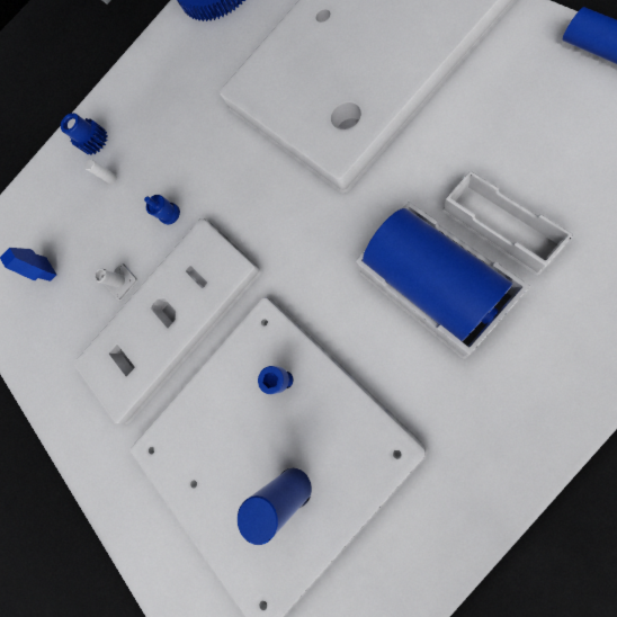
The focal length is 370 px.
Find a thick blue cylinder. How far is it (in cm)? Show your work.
Location: (400, 247)
Opposite edges: (374, 233), (493, 316)
Apparent span = sqrt((493 - 374)^2 + (316 - 233)^2) = 145 px
True span ≈ 6.1 cm
Distance = focal length * true span / apparent span = 370 * 6.1 / 145 = 15.6 cm
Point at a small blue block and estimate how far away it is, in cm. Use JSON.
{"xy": [36, 268], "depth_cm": 23.3}
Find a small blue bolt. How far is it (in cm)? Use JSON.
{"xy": [282, 379], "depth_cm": 16.5}
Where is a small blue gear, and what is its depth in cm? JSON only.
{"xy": [88, 130], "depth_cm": 25.2}
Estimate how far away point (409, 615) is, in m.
0.157
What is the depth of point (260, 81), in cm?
22.2
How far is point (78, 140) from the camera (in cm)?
25.2
